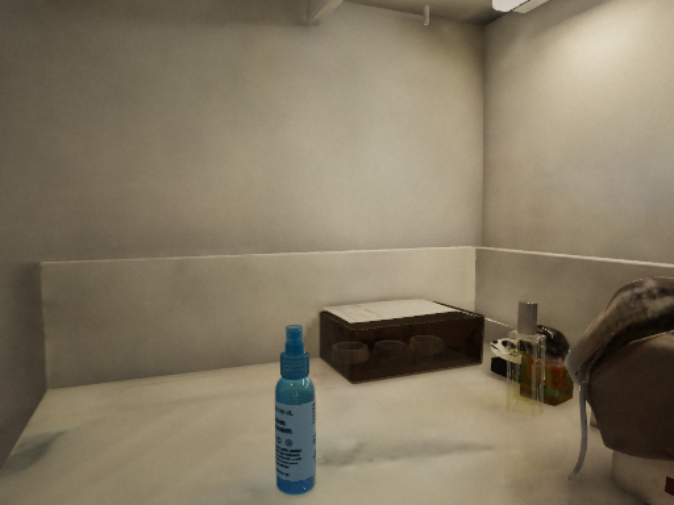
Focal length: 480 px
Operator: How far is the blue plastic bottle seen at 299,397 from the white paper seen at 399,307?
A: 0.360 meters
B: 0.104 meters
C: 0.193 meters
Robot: A
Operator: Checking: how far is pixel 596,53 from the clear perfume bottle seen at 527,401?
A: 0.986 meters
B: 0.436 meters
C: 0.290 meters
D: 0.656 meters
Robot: B
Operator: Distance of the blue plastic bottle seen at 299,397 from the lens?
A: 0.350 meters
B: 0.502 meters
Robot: A
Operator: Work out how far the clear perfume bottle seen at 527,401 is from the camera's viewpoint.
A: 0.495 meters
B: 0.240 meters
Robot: A
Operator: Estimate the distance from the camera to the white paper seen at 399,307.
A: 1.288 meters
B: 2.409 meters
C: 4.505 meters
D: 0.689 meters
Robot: D
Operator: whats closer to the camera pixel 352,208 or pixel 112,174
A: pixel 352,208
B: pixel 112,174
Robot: B
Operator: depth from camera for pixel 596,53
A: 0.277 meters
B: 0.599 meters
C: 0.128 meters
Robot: B
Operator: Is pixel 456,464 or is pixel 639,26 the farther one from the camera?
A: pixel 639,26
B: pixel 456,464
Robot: A
